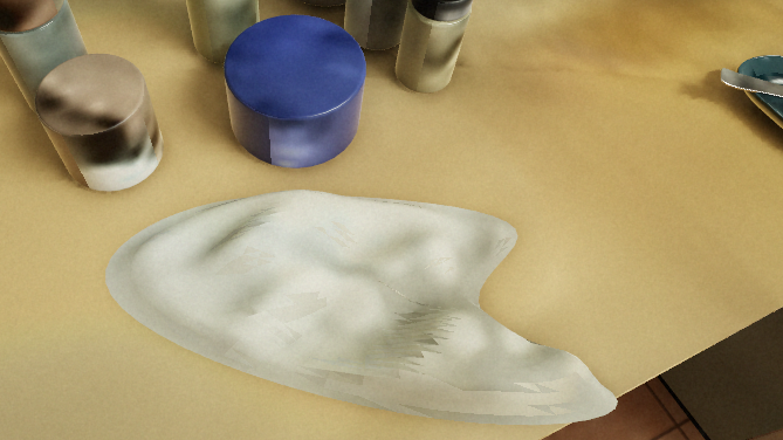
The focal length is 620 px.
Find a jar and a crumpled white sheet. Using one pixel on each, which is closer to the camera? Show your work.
Jar: at (439, 41), depth ≈ 44.5 cm
Crumpled white sheet: at (410, 349), depth ≈ 35.2 cm
Comparison: 35.2 < 44.5
Closer: crumpled white sheet
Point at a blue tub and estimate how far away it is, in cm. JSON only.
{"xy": [283, 117], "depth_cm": 40.4}
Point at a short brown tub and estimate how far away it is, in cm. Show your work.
Pixel: (88, 139)
Opposite edges: (71, 58), (134, 184)
Apparent size = √((134 - 71)² + (184 - 58)²) = 141 px
Physical size ≈ 9.5 cm
Distance = focal length × physical size / apparent size = 620 × 9.5 / 141 = 41.8 cm
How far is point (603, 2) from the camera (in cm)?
55.5
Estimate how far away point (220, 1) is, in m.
0.45
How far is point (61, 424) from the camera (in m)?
0.36
